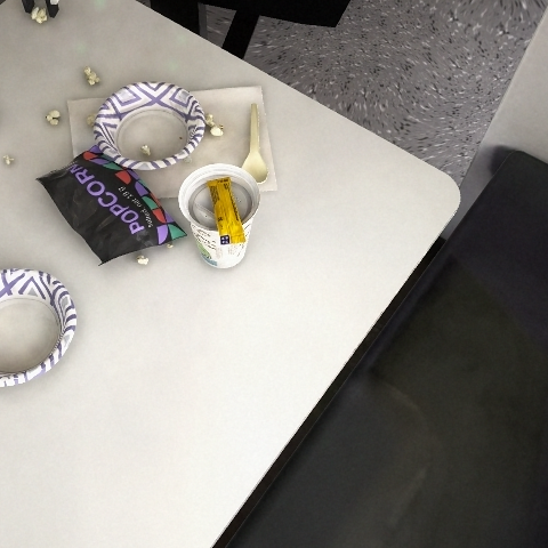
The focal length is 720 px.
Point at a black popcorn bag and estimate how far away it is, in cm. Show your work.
Pixel: (89, 178)
Edges: (76, 232), (144, 183)
Apparent span = √((144 - 76)² + (232 - 183)²) = 84 px
Actual span ≈ 11.1 cm
Depth = focal length × actual span / apparent span = 720 × 11.1 / 84 = 95.1 cm
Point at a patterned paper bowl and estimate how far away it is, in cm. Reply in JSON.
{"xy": [2, 325], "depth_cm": 87.7}
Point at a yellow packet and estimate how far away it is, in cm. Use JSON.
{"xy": [228, 233], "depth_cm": 78.0}
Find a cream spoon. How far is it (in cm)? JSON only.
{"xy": [252, 168], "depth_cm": 97.8}
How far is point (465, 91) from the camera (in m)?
2.010
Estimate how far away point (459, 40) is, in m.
2.100
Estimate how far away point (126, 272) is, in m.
0.911
